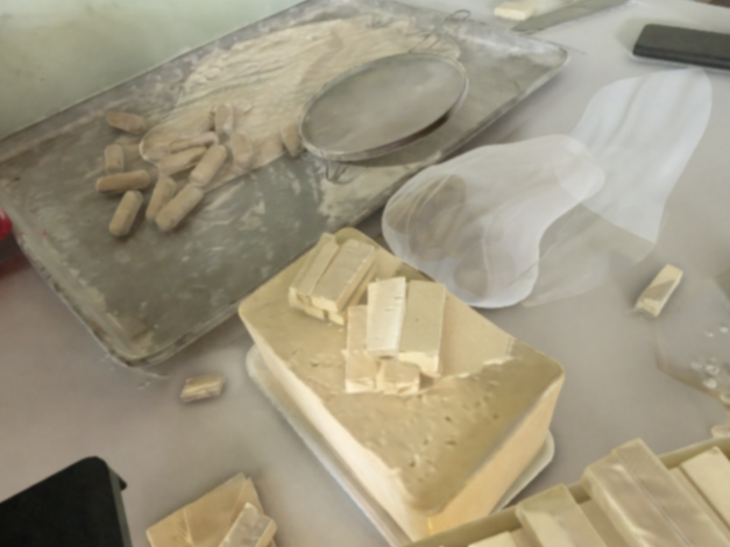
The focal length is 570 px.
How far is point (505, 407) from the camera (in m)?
0.28
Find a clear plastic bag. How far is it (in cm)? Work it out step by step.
Location: (619, 151)
Opposite edges: (537, 137), (603, 282)
Size in the image = √((603 - 537)² + (282 - 137)²) = 159 px
Physical size ≈ 12.5 cm
Distance = focal length × physical size / size in the image = 570 × 12.5 / 159 = 44.8 cm
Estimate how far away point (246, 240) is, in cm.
52.5
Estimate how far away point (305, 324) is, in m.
0.35
